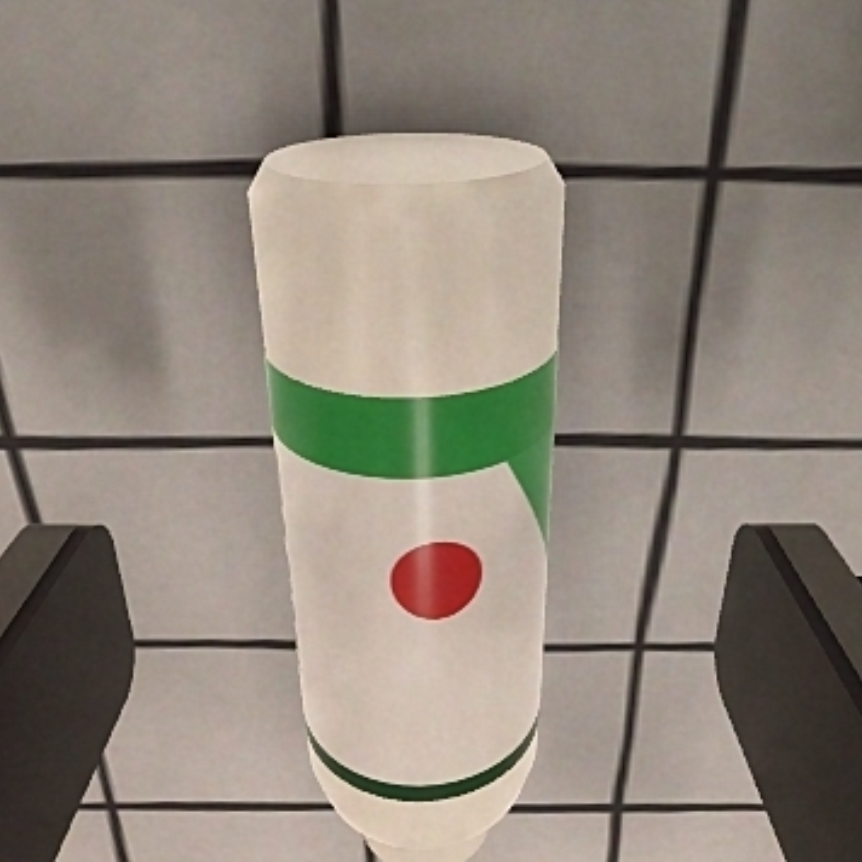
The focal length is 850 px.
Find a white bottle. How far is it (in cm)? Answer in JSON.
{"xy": [366, 456], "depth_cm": 8.5}
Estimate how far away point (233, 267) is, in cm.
11.1
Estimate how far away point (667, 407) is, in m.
0.120
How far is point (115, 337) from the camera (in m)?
0.115
